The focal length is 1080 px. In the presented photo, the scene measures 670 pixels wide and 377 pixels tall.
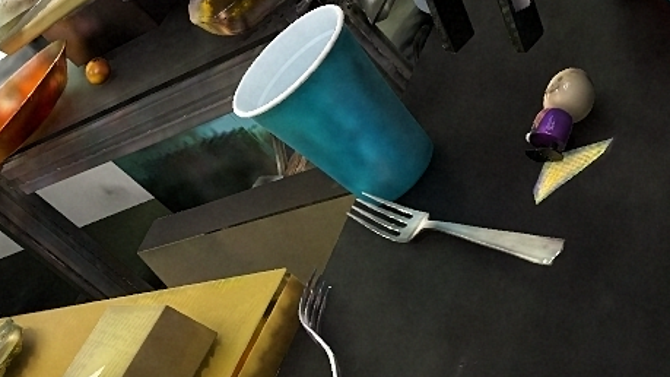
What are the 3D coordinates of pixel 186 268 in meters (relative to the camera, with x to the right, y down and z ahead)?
(-0.163, 0.087, 1.179)

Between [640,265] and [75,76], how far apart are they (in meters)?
0.909

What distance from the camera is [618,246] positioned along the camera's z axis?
540mm

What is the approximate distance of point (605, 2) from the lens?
2.316 feet

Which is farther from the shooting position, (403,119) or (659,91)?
(403,119)

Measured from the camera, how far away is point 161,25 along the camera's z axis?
3.822 feet

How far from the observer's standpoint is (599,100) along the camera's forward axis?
0.636 m

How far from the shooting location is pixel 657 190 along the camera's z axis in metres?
0.547

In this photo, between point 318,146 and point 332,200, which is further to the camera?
point 332,200

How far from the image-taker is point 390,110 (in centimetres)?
70.2

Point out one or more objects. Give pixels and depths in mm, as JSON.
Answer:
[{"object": "silver fork", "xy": [516, 246], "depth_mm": 593}, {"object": "blue cup", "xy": [326, 94], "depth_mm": 670}, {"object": "orange bowl", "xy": [44, 70], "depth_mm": 1294}]

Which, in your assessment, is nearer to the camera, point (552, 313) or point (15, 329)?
point (552, 313)

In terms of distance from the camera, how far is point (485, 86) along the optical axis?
0.744m

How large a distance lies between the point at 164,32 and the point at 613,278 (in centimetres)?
71.6

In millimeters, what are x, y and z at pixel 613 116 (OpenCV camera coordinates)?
(159, -41, 616)

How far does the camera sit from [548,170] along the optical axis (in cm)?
62.6

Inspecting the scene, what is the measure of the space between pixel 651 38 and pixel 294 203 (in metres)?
0.434

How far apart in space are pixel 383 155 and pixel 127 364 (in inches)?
8.29
